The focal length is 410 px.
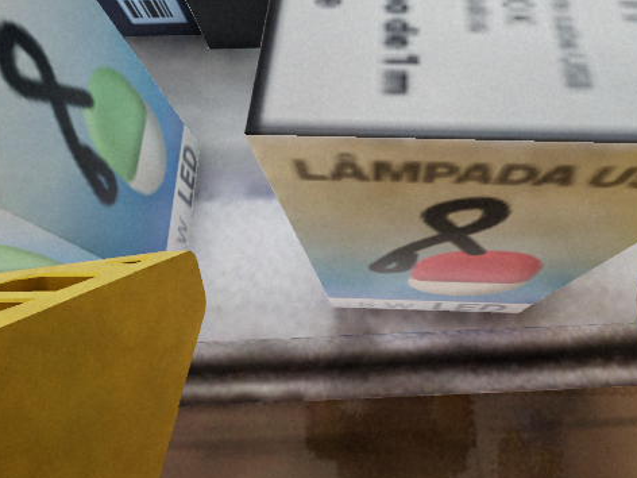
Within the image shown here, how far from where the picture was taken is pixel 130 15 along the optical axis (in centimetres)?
17.8

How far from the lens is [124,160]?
114 millimetres

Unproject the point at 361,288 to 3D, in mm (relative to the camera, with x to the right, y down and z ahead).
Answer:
(12, 13, 107)

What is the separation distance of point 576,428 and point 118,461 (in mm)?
214

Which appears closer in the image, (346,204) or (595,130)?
(595,130)

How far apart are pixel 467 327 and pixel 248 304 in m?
0.07

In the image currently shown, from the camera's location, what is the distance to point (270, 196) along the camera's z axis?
5.95 inches

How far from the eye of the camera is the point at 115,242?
0.355ft

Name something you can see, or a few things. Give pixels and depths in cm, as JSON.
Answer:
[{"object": "led bulb box", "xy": [414, 155], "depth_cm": 4.6}]

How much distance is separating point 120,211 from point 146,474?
0.07 metres

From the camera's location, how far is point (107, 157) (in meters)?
0.11

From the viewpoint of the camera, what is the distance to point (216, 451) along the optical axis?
0.706ft

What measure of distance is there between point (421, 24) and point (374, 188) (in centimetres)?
2.1

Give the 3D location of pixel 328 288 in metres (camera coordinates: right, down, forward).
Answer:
(0.004, 0.013, 0.109)

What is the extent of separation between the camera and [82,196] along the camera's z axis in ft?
0.32

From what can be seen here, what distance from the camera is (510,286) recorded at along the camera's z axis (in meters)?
0.10
